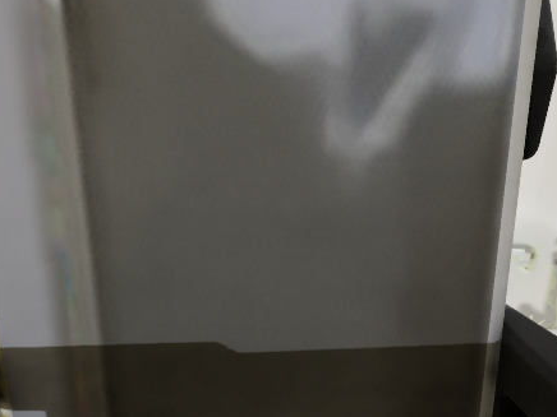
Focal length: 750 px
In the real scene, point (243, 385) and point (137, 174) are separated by 1.3 inches, point to point.
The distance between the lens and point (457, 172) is 3.7 inches.
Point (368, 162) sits 3.6 inches from the camera.
